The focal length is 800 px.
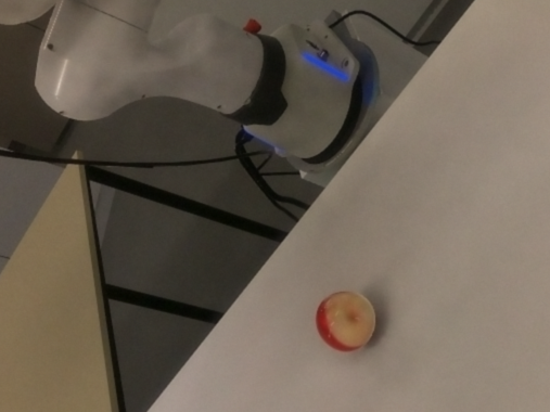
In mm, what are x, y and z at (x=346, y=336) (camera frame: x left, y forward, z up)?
(-66, 733, -120)

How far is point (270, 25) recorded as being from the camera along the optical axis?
1.876m

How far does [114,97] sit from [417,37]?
126.4 centimetres

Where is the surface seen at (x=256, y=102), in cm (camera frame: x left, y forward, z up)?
(2.3, 103.6, 13.3)

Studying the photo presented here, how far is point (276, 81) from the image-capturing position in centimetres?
103.4

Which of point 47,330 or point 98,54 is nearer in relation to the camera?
point 98,54

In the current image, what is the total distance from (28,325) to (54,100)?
2.899ft

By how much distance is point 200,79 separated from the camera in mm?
994

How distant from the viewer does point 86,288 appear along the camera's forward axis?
1.508 m

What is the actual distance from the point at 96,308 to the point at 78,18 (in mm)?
671

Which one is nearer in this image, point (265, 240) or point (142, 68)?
point (142, 68)

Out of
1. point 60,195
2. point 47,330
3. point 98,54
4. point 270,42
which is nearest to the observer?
point 98,54

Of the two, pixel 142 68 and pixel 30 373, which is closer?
pixel 142 68

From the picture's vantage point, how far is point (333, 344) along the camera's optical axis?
2.437ft

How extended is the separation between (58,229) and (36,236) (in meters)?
0.124

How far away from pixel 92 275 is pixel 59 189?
0.357 meters

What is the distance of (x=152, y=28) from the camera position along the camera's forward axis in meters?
1.799

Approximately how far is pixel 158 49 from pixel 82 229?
71.9 centimetres

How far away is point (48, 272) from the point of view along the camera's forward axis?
169.2 cm

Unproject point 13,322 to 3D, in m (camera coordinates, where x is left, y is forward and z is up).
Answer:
(0.572, 1.775, -0.256)

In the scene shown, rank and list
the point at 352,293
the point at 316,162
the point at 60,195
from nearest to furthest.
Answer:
1. the point at 352,293
2. the point at 316,162
3. the point at 60,195

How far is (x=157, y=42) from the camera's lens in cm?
101.2

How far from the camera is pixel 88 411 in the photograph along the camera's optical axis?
135.2 cm
